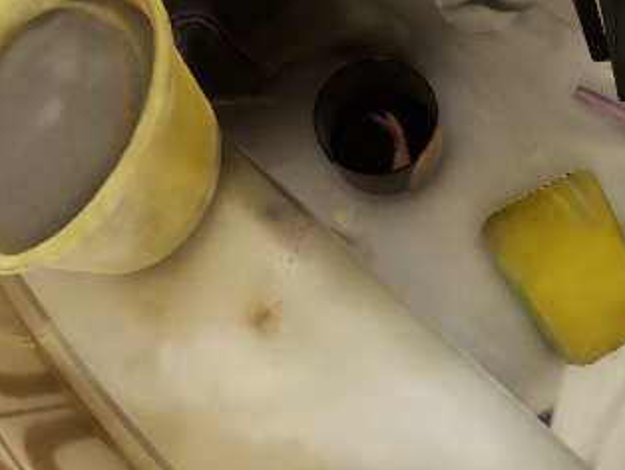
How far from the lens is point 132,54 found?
0.181 meters

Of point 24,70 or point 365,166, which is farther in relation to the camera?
point 365,166

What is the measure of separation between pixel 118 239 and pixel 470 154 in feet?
0.794

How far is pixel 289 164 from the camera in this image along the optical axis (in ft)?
1.222

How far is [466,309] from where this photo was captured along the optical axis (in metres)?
0.330

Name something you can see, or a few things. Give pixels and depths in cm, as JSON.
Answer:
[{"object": "yellow cup", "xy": [68, 68], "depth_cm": 18.7}, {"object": "yellow sponge", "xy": [604, 285], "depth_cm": 29.1}, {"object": "dark pot", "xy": [363, 112], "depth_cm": 36.4}]

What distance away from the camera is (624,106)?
0.321 meters

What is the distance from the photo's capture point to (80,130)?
18.0cm

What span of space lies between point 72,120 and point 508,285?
0.863 ft

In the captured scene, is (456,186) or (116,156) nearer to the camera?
(116,156)

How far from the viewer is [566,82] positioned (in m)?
0.342

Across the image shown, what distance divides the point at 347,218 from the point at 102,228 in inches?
8.20

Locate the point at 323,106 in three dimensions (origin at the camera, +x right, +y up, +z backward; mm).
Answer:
(6, 79, -337)

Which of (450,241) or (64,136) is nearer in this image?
(64,136)

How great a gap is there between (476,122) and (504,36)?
0.232 feet

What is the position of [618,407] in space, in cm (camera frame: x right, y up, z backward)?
(18.9, -10.8, -29.7)

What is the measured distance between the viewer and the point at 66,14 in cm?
19.3

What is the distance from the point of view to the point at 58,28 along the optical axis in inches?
7.58
